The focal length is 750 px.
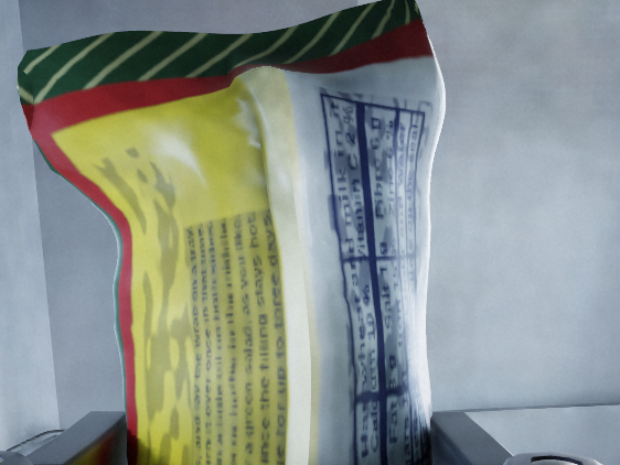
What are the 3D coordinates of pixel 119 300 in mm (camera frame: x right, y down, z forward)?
(-30, 11, 116)

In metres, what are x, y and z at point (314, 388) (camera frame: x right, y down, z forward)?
(0.001, 0.020, 0.095)

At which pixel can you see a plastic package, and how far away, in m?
(252, 251), 0.104 m

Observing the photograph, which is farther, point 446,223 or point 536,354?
point 536,354

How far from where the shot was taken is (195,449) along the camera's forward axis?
0.340ft

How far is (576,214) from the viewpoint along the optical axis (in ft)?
0.976

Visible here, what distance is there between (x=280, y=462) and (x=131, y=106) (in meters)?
0.058

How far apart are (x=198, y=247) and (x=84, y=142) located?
0.085 feet

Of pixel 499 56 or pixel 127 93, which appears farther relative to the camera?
pixel 499 56

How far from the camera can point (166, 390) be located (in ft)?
0.357

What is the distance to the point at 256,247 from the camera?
0.104m

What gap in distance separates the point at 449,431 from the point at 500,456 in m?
0.015

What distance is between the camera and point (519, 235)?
0.976ft

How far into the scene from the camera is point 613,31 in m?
0.275

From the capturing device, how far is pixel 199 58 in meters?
0.120

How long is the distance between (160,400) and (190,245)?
0.076 feet

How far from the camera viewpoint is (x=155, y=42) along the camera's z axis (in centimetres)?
12.0

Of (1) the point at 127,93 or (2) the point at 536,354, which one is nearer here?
(1) the point at 127,93
